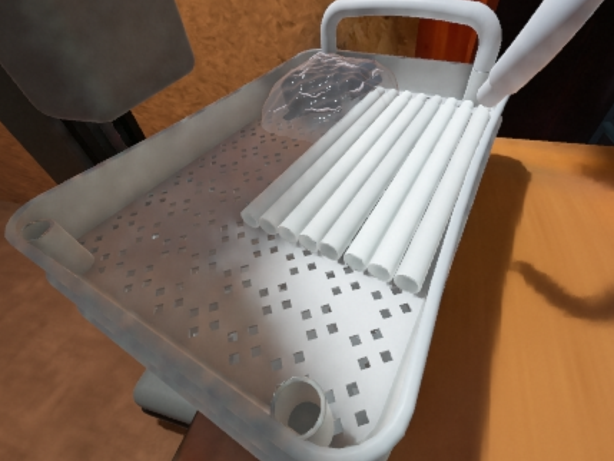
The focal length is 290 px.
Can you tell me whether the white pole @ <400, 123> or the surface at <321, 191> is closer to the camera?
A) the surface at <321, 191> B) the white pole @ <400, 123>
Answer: A
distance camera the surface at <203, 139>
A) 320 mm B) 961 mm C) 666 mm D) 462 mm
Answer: A
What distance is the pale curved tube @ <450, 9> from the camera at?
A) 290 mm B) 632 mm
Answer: A
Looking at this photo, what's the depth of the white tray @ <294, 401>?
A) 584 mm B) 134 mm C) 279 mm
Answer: B
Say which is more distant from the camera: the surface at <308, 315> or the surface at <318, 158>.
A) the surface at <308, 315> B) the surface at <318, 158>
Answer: B
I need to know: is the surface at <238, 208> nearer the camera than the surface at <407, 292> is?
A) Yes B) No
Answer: B
